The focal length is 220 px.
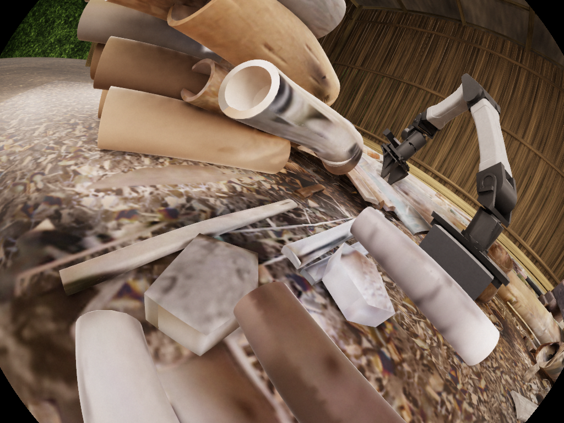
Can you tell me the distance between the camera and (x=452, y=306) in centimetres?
10.2

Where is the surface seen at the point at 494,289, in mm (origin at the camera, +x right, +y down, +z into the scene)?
(502, 185, 327)

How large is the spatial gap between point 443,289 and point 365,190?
14.52 inches

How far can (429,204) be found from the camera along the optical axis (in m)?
0.643

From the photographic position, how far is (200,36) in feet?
0.609

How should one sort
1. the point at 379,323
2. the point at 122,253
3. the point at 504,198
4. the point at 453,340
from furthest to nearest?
the point at 504,198 → the point at 379,323 → the point at 122,253 → the point at 453,340

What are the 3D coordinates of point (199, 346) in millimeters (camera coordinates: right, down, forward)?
(-48, 78, 106)

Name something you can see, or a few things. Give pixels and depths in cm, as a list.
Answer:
- short block (210, 271): 13.3 cm
- loose pale bamboo strip (135, 254): 14.3 cm
- grey bamboo strip (309, 273): 21.7 cm

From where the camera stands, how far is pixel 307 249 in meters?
0.222

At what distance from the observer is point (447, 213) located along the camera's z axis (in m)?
0.607

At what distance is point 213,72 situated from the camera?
0.820 feet

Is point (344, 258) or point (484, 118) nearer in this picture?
point (344, 258)

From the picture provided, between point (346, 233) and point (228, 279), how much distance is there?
198mm

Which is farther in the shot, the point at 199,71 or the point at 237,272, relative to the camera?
the point at 199,71

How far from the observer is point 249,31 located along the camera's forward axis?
18.8 cm

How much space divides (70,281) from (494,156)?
0.572m

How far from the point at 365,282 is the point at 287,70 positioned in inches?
11.22

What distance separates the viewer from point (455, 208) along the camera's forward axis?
0.803m
